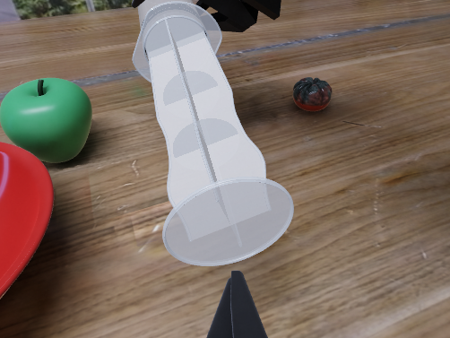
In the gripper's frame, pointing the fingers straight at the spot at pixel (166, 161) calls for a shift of 6.1 centimeters to the left and 6.3 centimeters down.
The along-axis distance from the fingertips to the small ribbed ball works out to 25.9 centimeters.
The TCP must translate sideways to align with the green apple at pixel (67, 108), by 13.0 centimeters to the left.
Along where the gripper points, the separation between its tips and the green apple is 17.2 centimeters.
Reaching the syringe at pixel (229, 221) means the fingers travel 0.2 centimeters to the left, 1.0 centimeters up and 2.1 centimeters forward.
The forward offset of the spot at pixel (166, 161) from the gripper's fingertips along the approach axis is 18.6 centimeters.
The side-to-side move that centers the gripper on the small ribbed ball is 7.2 centimeters to the right.
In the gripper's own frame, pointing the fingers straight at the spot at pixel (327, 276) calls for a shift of 5.9 centimeters to the right and 8.5 centimeters down.
